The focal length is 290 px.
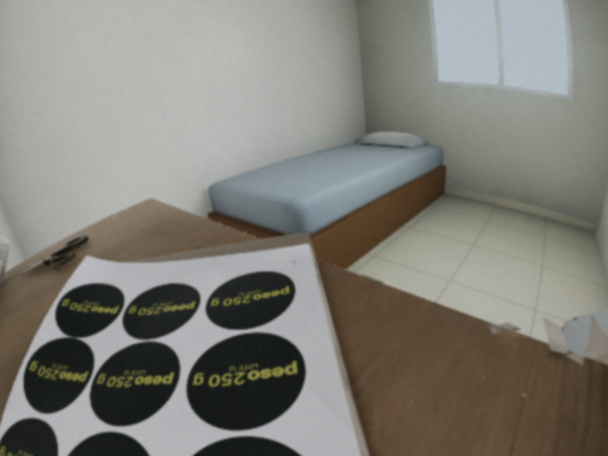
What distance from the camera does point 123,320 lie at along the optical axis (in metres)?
0.170

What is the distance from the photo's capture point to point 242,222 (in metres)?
1.639

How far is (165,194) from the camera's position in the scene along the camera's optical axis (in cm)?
167.2

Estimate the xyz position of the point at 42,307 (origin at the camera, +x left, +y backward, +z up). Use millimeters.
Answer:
(266, -204, -69)

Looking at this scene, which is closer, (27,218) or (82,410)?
(82,410)

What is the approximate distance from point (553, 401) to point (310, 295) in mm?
148

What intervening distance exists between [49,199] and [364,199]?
174.9cm

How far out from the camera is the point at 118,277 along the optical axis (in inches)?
8.40

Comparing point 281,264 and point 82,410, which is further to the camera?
point 281,264

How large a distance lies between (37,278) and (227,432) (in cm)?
36.1

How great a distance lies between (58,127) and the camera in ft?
3.623

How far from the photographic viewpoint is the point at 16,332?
0.168 metres

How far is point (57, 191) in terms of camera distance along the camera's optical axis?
1.175 meters

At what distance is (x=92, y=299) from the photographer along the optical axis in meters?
0.184

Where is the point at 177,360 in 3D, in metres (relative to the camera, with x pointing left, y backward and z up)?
(0.071, -0.138, -0.070)

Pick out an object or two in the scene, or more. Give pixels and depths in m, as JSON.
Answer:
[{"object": "black handled scissors", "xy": [56, 260], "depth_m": 0.290}]

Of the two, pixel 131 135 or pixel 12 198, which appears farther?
pixel 131 135

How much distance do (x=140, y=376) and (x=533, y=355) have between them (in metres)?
0.211
